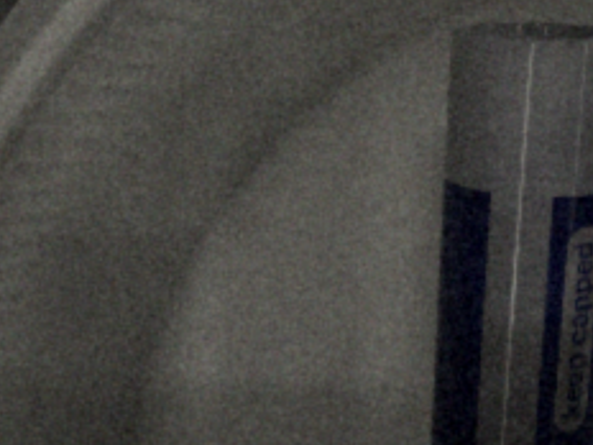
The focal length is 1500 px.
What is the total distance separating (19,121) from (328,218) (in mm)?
48

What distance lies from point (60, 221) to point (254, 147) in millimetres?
29

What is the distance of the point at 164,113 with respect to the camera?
0.623 feet

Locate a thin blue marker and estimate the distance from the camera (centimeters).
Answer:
(530,308), 15.0 centimeters

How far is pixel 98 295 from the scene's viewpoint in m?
0.20

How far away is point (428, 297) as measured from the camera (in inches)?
8.30

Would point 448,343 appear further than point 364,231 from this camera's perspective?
No

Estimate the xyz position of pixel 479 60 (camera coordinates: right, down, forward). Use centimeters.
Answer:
(1.8, -1.6, 14.7)

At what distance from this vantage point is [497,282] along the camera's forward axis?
150 mm

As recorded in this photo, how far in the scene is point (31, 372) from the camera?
0.651 ft

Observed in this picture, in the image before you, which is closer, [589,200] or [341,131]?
[589,200]

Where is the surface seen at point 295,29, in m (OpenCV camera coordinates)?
(0.000, -0.024, 0.191)

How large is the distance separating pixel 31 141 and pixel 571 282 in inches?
2.78

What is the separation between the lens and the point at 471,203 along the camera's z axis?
15.1cm

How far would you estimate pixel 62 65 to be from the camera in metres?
0.18

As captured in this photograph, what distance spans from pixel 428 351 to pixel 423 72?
0.130 feet

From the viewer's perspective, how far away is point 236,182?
206mm
